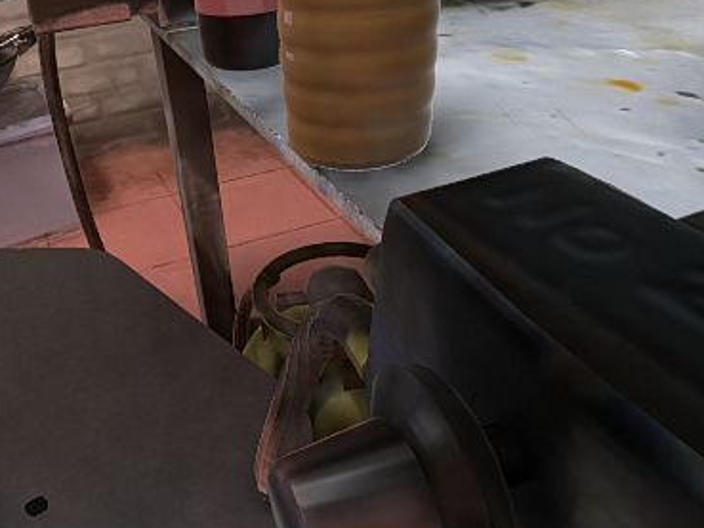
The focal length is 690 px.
(1) What is the Euclidean distance between the large brown bottle at x=357, y=82 and the spot at pixel x=184, y=382?
Solution: 23.8 cm
(2) How far away from the viewer does the spot at pixel x=184, y=382 sit?
Solution: 44.8 cm
(3) What distance is there between the spot at pixel x=155, y=315 and the burner knob at x=359, y=511?
Solution: 44.5 cm
